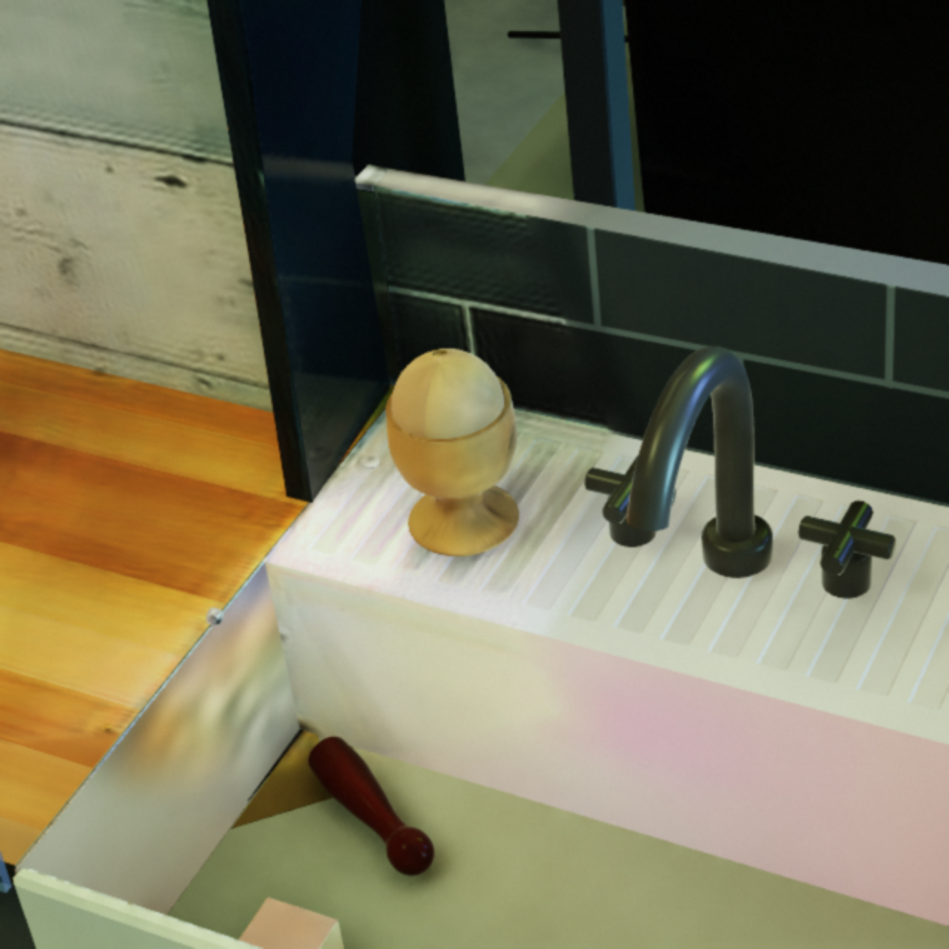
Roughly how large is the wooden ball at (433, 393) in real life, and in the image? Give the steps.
Actual size ≈ 4.0 cm
Endpoints: (393, 393), (502, 393)
Size in pixels = 502 - 393 = 109 px
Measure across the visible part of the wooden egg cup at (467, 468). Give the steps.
Actual size ≈ 4.0 cm
Endpoints: (403, 478), (511, 462)
Size in pixels = sqrt((511 - 403)^2 + (478 - 462)^2) = 109 px
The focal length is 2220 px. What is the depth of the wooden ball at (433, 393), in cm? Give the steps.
Distance from the camera = focal length * actual size / size in pixels = 2220 * 4.0 / 109 = 81.5 cm
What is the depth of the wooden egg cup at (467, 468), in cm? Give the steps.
Distance from the camera = focal length * actual size / size in pixels = 2220 * 4.0 / 109 = 81.5 cm
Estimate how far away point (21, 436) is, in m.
0.925
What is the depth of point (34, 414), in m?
0.937
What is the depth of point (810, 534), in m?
0.793
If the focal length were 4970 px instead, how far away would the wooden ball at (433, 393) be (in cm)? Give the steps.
Distance from the camera = focal length * actual size / size in pixels = 4970 * 4.0 / 109 = 182.4 cm
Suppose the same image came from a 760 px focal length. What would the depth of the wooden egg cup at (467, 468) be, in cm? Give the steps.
Distance from the camera = focal length * actual size / size in pixels = 760 * 4.0 / 109 = 27.9 cm
